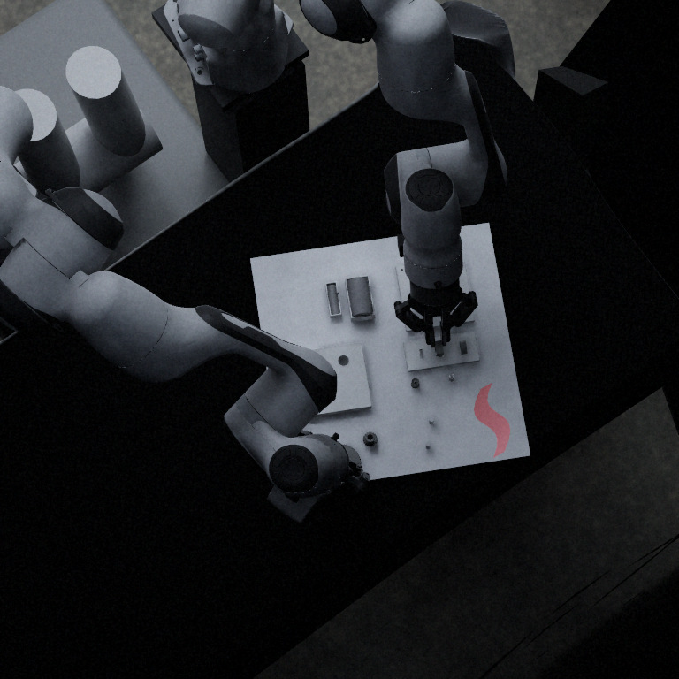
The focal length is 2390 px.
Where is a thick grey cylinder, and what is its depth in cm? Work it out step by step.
Location: (361, 301)
Endpoints: (356, 277), (362, 315)
Size in pixels = √((362 − 356)² + (315 − 277)²) = 38 px
Real size ≈ 6.2 cm
Depth = focal length × real size ÷ size in pixels = 2390 × 6.2 ÷ 38 = 389.9 cm
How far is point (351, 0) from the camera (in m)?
3.23
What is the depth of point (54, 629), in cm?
365.0
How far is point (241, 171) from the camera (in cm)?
416.4
